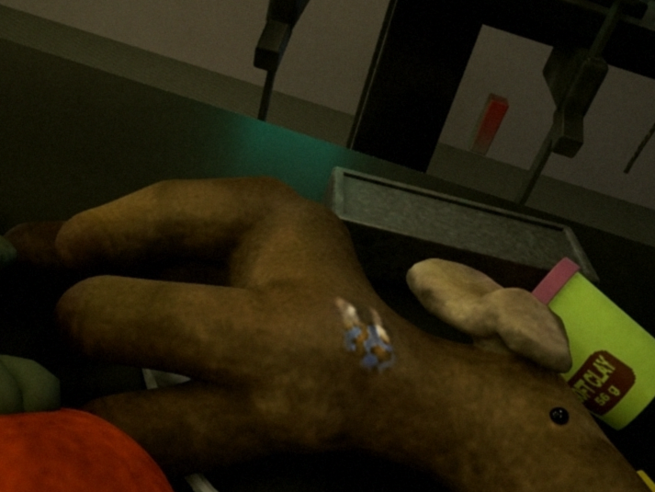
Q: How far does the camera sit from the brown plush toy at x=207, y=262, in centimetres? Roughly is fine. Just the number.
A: 23
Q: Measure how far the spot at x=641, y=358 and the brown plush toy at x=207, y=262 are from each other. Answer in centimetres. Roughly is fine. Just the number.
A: 16
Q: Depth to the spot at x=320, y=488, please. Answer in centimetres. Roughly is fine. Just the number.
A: 20
